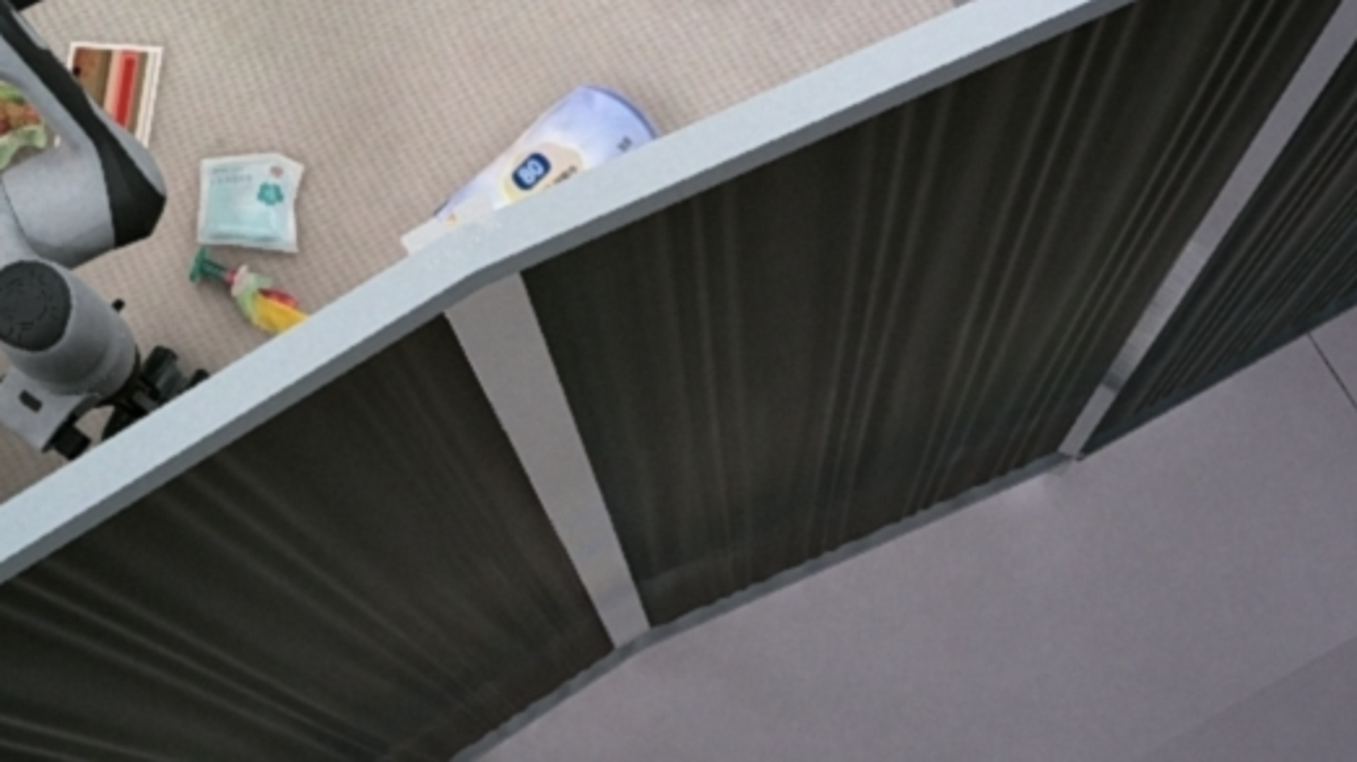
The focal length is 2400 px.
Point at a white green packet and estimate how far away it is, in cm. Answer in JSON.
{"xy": [245, 217], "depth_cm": 228.4}
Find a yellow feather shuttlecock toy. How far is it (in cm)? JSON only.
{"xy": [261, 308], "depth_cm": 226.0}
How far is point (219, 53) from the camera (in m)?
2.35
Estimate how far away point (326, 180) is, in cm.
230.4
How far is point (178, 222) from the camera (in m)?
2.30
